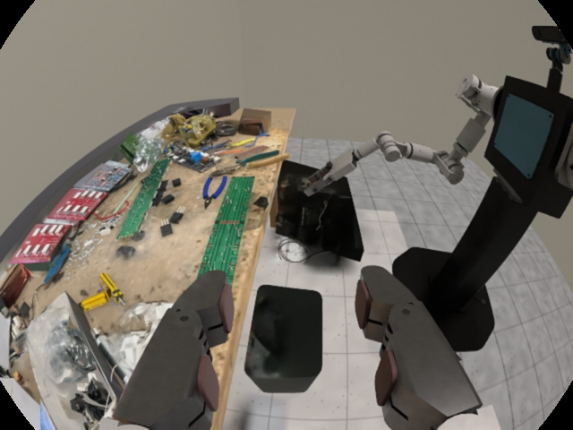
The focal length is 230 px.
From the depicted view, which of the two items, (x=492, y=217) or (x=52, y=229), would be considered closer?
(x=52, y=229)

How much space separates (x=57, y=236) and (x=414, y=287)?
1.13 meters

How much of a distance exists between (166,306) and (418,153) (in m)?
0.99

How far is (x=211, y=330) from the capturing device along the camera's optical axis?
124mm

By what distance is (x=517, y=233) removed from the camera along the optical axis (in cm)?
42.4

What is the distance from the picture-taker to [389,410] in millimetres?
67

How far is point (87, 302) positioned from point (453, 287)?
984 mm

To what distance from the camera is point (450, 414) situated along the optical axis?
1.67 inches

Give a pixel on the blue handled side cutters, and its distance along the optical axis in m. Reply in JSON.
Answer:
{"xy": [208, 181], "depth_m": 0.473}

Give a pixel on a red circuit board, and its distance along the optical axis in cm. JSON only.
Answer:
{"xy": [47, 238], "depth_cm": 27.2}

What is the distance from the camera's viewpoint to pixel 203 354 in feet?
0.29

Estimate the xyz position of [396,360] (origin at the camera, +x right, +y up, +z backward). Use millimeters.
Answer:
(47, -63, -77)

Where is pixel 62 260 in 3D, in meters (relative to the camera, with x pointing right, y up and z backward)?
(-0.429, -0.087, -0.279)

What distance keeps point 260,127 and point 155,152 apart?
12.99 inches

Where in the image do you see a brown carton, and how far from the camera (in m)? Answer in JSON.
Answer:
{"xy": [250, 117], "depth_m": 0.644}

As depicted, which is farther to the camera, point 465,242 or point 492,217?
point 465,242

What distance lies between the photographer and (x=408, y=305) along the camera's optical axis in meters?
0.11

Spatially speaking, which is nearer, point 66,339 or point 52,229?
point 66,339

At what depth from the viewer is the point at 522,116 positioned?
0.31 metres

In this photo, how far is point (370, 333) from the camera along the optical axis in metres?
0.13
